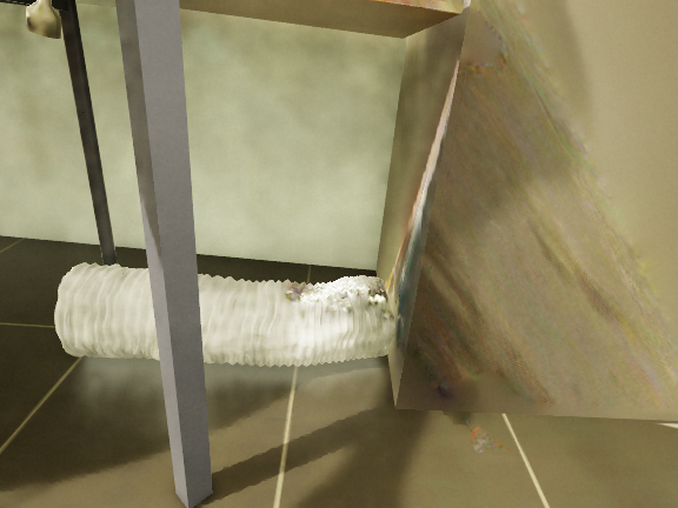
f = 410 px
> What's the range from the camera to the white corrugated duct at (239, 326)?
approximately 913 millimetres
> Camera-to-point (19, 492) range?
approximately 710 millimetres
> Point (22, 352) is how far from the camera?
approximately 1004 millimetres
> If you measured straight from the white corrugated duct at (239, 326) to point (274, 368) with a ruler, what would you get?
approximately 171 millimetres
